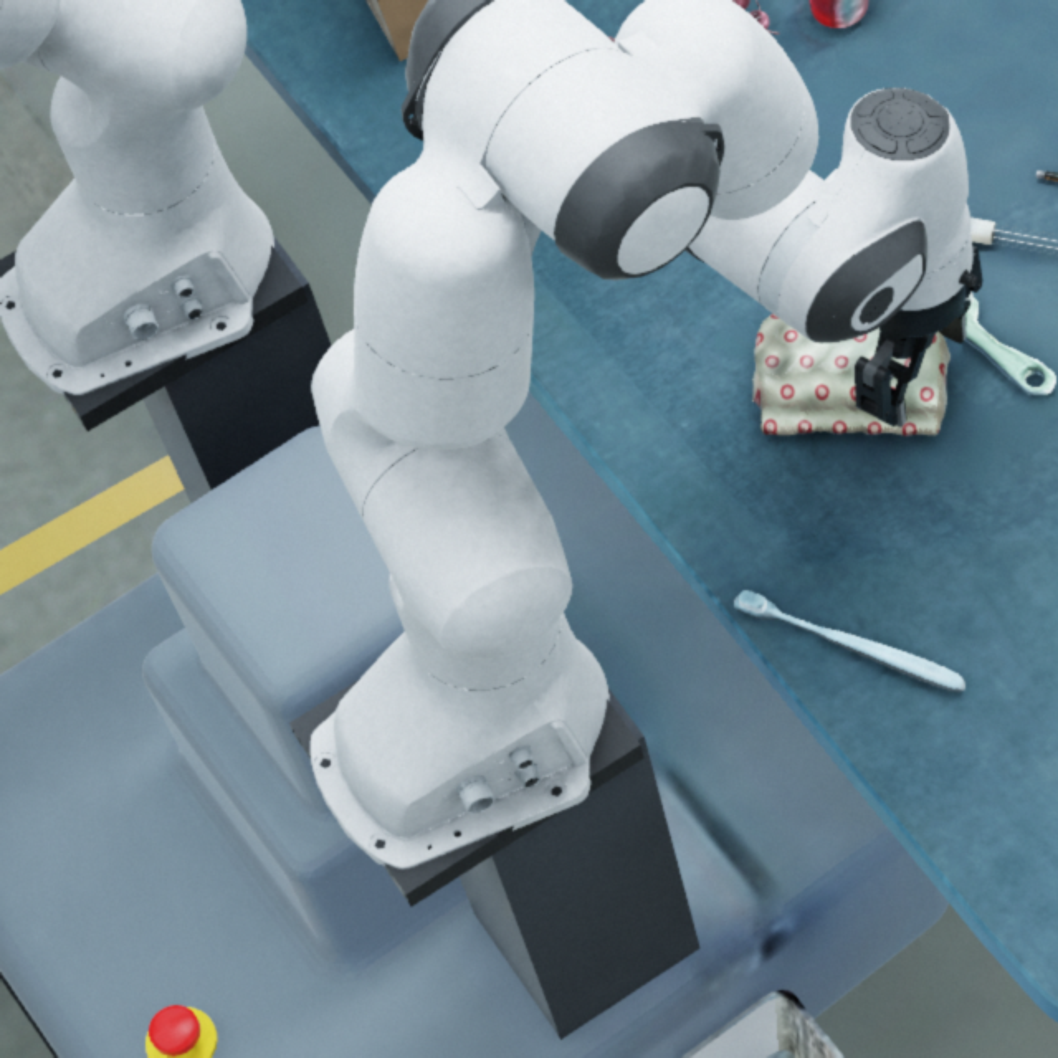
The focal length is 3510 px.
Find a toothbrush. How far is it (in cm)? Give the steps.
Pixel: (911, 667)
Edge pixels: (735, 597), (965, 685)
Size in the image = sqrt((965 - 735)^2 + (685 - 597)^2) = 246 px
True size: about 18.7 cm
Distance from the camera = focal length * true size / size in the image = 3510 * 18.7 / 246 = 266.8 cm
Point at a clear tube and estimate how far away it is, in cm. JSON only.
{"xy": [1017, 237], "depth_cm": 278.1}
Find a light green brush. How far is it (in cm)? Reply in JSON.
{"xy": [1000, 352], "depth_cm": 273.9}
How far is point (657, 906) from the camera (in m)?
2.85
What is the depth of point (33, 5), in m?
2.37
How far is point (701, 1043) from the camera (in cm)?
302.5
